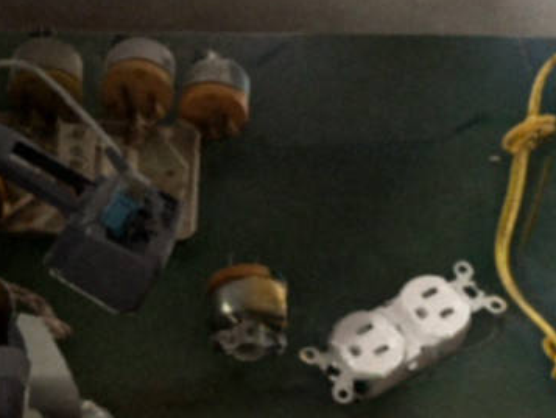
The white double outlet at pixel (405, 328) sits 0.74 m from the camera.
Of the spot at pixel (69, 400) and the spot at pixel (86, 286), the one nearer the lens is the spot at pixel (69, 400).
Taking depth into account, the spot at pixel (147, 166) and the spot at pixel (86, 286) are 0.23 m apart.
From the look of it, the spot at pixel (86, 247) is 0.56 m from the camera.
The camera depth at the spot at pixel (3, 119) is 0.80 m.
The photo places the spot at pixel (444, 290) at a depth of 0.75 m.
